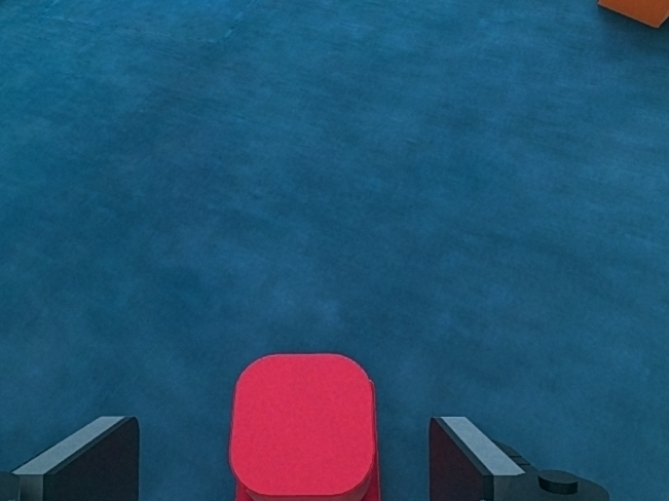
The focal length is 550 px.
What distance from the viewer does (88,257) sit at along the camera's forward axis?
19.7cm

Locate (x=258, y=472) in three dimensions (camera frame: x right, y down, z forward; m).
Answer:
(-0.014, 0.041, 0.101)

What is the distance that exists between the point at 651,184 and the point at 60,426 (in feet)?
0.732

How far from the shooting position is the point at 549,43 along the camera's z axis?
0.847ft

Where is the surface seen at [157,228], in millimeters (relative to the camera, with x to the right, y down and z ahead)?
(-67, -8, 204)

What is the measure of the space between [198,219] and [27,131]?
0.310 ft

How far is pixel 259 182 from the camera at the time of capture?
8.48 inches

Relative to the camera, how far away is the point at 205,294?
18.8 cm

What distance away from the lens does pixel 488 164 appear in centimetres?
21.8

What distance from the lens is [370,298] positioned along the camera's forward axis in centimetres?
18.6

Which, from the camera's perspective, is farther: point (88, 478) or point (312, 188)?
point (312, 188)

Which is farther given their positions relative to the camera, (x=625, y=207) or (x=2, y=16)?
(x=2, y=16)

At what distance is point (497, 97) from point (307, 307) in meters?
0.129

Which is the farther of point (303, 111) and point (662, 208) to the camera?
point (303, 111)

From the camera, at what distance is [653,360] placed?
173 millimetres

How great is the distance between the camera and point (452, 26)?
0.267 meters

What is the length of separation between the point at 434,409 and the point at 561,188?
0.102 m
